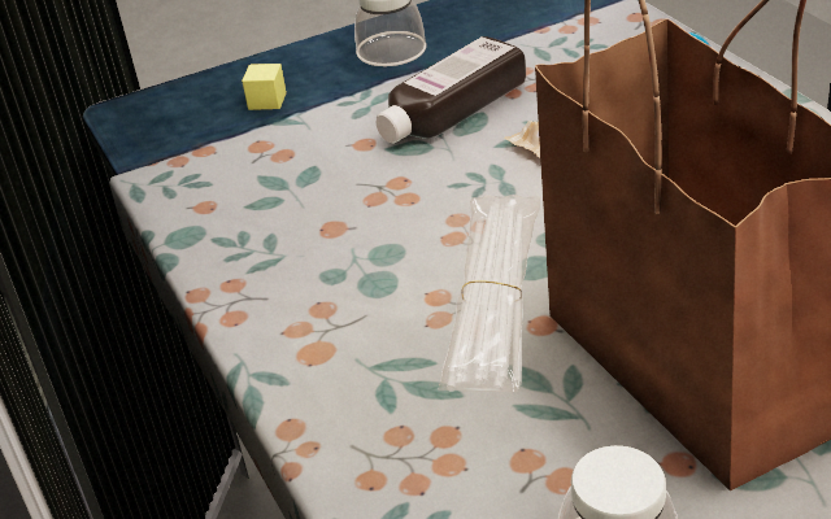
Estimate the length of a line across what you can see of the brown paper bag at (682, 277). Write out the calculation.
Real span ≈ 27.9 cm
Edge pixels: (682, 28), (682, 445)
Span in pixels = 445 - 28 = 417 px
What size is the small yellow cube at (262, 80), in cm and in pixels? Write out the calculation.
Real span ≈ 4.5 cm
Edge pixels: (262, 65), (264, 108)
Span in pixels = √((264 - 262)² + (108 - 65)²) = 43 px
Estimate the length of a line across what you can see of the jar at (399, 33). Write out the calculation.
Real span ≈ 7.4 cm
Edge pixels: (354, 39), (424, 30)
Span in pixels = √((424 - 354)² + (39 - 30)²) = 71 px
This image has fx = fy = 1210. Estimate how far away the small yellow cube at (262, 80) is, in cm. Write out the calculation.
Distance from the camera = focal length · real span / span in pixels = 1210 · 4.5 / 43 = 126.6 cm
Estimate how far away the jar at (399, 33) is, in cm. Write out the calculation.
Distance from the camera = focal length · real span / span in pixels = 1210 · 7.4 / 71 = 126.1 cm
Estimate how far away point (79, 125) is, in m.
1.287
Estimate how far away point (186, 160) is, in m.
1.159
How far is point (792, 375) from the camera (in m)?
0.745
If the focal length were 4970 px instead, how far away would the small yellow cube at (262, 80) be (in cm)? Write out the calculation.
Distance from the camera = focal length · real span / span in pixels = 4970 · 4.5 / 43 = 520.1 cm
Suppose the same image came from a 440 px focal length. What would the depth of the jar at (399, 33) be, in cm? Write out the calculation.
Distance from the camera = focal length · real span / span in pixels = 440 · 7.4 / 71 = 45.9 cm
